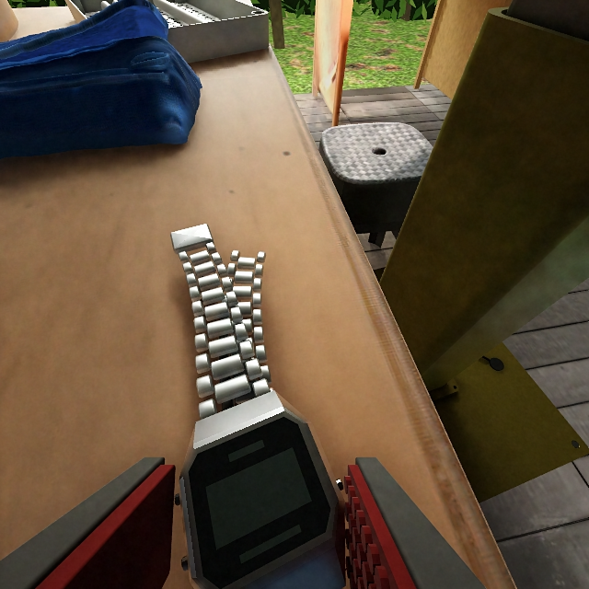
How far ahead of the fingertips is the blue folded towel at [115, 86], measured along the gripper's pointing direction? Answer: 92 millimetres.
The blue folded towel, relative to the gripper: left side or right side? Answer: Left.
